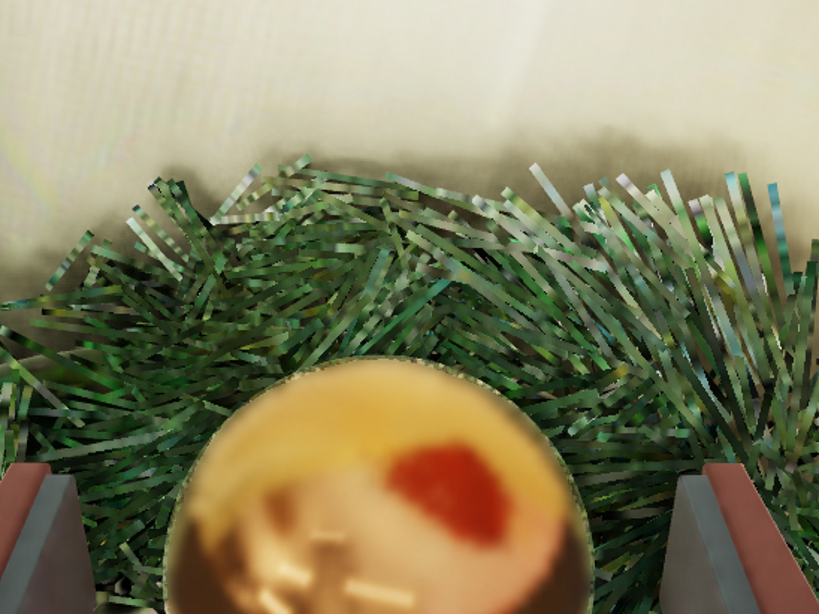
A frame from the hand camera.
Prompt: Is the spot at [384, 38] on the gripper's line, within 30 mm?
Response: Nope.

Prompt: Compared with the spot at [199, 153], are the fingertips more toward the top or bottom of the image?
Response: The fingertips are nearer the bottom of the image than the spot at [199, 153].

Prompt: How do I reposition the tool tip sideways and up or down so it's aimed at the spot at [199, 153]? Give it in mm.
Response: It needs 28 mm left and 24 mm up.

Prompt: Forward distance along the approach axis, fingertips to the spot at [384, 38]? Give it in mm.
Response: 53 mm along the approach axis.

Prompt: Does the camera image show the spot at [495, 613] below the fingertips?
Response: Yep.

